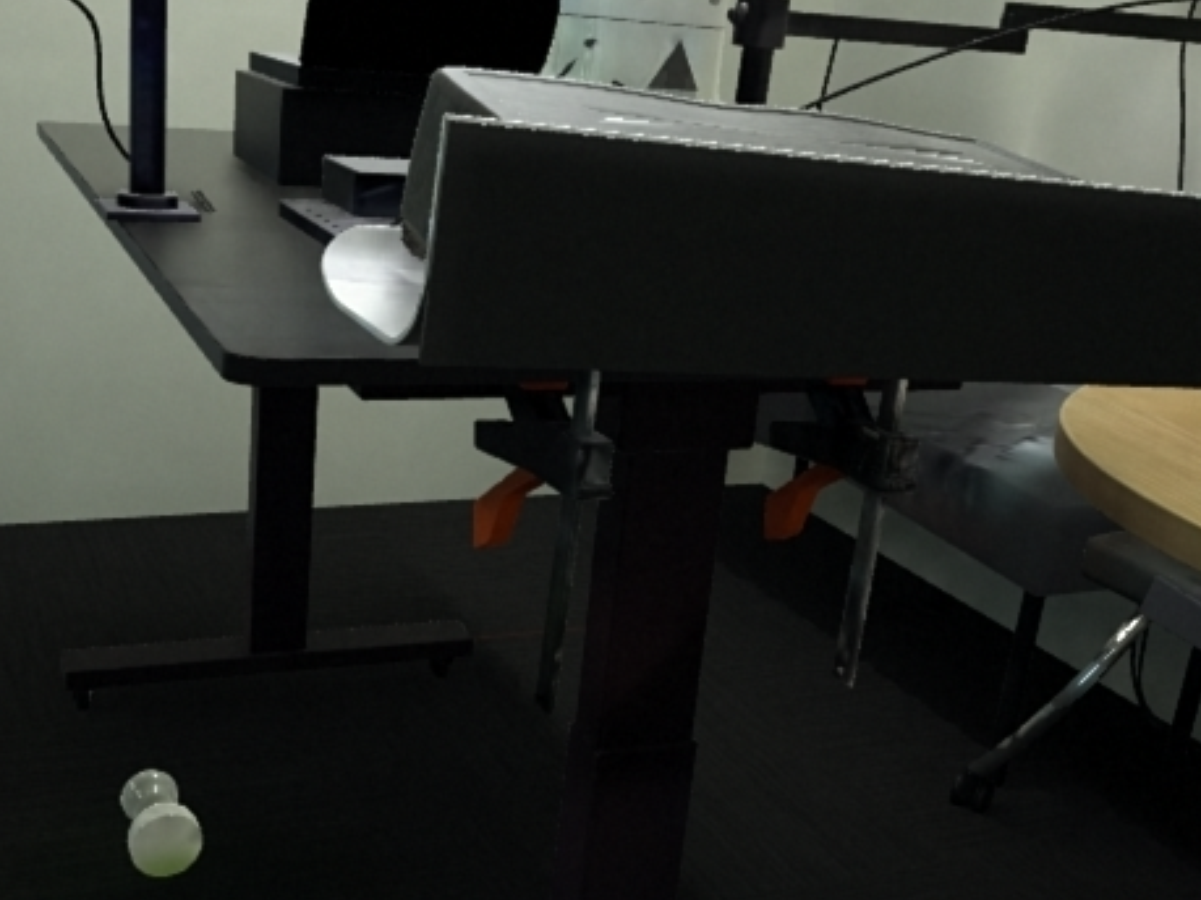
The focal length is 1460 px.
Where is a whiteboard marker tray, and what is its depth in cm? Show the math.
Location: (956, 247)
Endpoints: (817, 376), (824, 154)
Size in the image = sqrt((824 - 817)^2 + (376 - 154)^2) = 222 px
Real size: about 3.7 cm
Distance = focal length * real size / size in the image = 1460 * 3.7 / 222 = 24.3 cm
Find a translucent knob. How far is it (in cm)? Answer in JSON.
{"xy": [153, 838], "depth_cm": 22.3}
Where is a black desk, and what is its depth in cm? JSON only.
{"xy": [278, 299], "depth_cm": 89.1}
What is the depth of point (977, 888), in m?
1.75
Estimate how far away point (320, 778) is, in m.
1.86
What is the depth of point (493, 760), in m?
1.95
